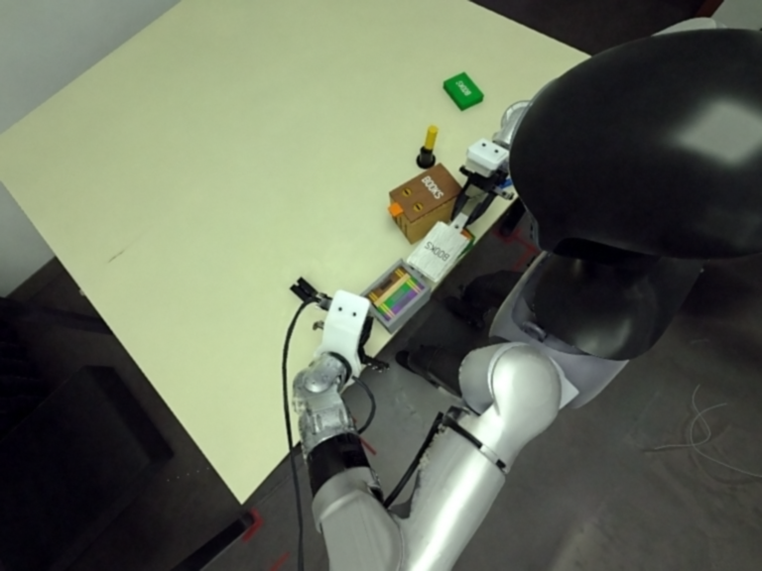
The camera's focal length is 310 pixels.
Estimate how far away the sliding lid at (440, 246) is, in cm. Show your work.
Real size ≈ 13.3 cm
Edge pixels: (420, 272), (466, 216)
Size in pixels = √((466 − 420)² + (272 − 216)²) = 72 px
Distance from the camera = focal length × real size ÷ size in pixels = 310 × 13.3 ÷ 72 = 57.3 cm
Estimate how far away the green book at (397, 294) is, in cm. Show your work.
Real size ≈ 8.5 cm
Edge pixels: (380, 313), (414, 278)
Size in pixels = √((414 − 380)² + (313 − 278)²) = 49 px
Distance from the camera = focal length × real size ÷ size in pixels = 310 × 8.5 ÷ 49 = 53.8 cm
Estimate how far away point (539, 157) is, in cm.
17.2
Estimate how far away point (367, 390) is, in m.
0.416
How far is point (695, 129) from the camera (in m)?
0.127
